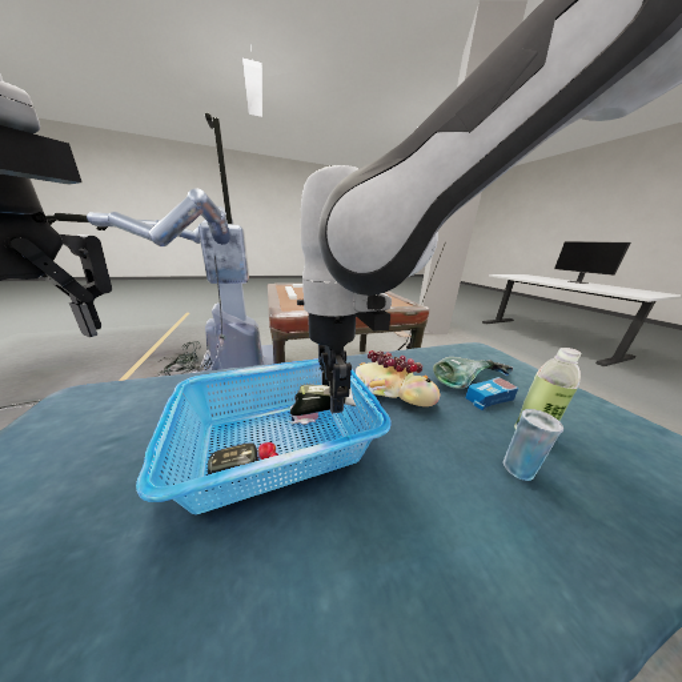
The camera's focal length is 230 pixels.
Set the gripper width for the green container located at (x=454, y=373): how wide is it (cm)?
8.7 cm
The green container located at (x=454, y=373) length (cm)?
12.8 cm
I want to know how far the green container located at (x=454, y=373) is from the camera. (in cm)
62.5 cm
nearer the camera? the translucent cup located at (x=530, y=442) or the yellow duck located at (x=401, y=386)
the translucent cup
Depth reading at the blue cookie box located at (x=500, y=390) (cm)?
59.2 cm
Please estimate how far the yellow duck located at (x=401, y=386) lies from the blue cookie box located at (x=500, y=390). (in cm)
26.1 cm
